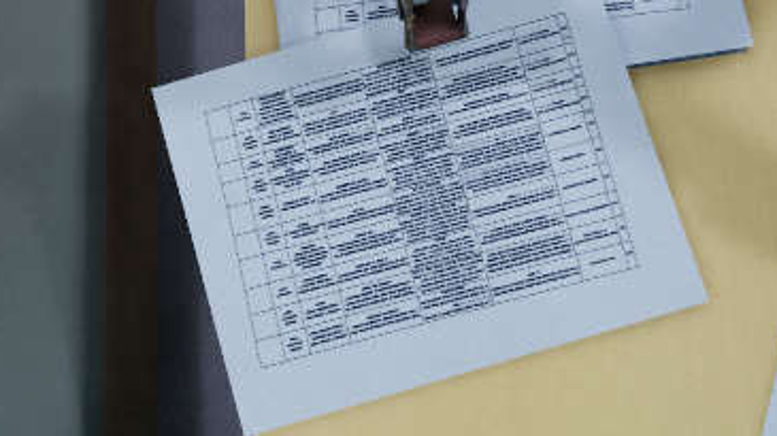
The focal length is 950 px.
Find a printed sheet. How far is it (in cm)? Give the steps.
Location: (552, 181)
Opposite edges: (198, 262), (646, 130)
Apparent span = sqrt((646 - 198)^2 + (262 - 130)^2) = 467 px
True span ≈ 27.9 cm
Depth = focal length * true span / apparent span = 950 * 27.9 / 467 = 56.8 cm
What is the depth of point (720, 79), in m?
0.578
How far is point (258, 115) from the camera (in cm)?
57.7
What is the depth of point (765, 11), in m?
0.586
